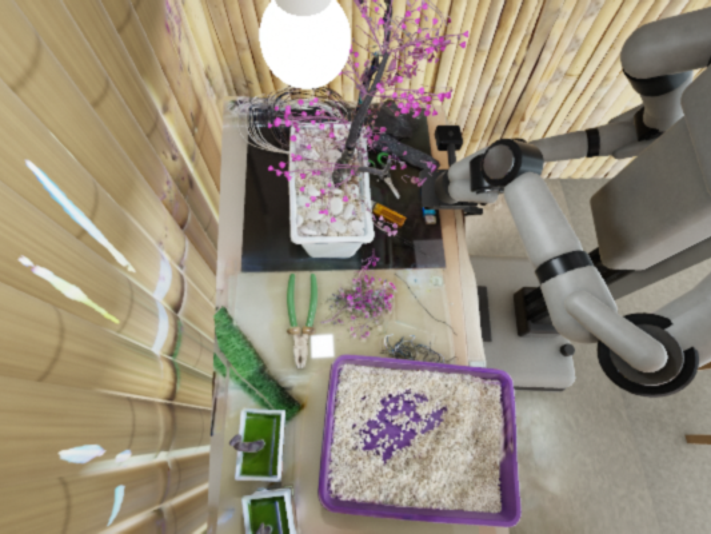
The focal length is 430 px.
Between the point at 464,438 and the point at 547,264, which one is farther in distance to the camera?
the point at 464,438

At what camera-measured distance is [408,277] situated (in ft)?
2.809

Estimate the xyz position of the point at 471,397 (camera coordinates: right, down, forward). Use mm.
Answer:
(203, 229, 757)

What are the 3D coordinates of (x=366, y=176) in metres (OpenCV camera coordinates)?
(0.019, -0.166, 0.785)

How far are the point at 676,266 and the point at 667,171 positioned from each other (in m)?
0.322

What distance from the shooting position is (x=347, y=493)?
27.51 inches

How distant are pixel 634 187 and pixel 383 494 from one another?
686 millimetres

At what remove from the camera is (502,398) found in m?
0.760

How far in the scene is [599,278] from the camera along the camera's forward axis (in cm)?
51.2

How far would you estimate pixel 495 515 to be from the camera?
69.0 cm

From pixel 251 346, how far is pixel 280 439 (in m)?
0.179

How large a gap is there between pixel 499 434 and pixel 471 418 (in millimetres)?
53

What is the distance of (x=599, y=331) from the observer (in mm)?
470

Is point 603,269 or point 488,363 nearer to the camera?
point 603,269

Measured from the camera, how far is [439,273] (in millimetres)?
863

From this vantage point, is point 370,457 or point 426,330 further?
point 426,330

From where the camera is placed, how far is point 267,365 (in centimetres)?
77.7
